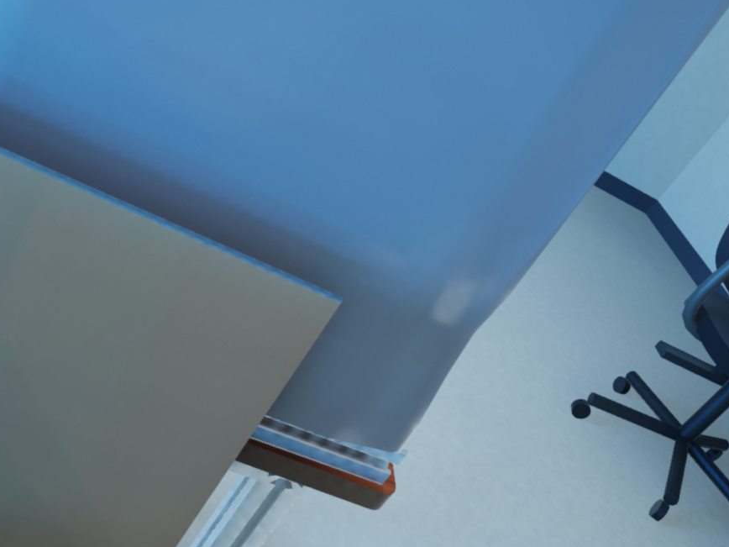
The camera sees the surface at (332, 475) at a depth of 60.1 centimetres.
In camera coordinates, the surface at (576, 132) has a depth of 47.5 centimetres.
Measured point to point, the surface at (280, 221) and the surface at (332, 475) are 21.2 centimetres apart.
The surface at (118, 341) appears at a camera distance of 47.2 centimetres.
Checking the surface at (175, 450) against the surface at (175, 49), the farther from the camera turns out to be the surface at (175, 450).
